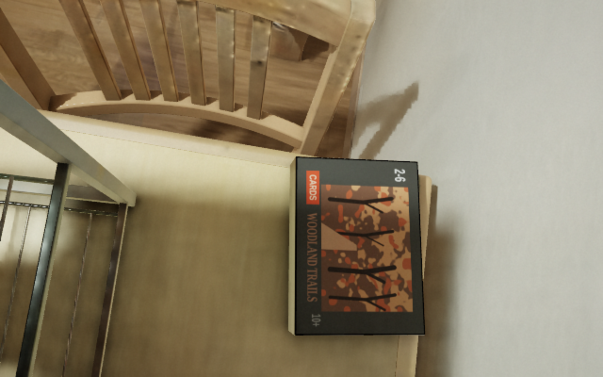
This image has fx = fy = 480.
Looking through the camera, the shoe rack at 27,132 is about 263 mm away.
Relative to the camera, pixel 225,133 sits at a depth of 1367 mm.
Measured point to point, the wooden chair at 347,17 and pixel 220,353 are 400 mm apart.
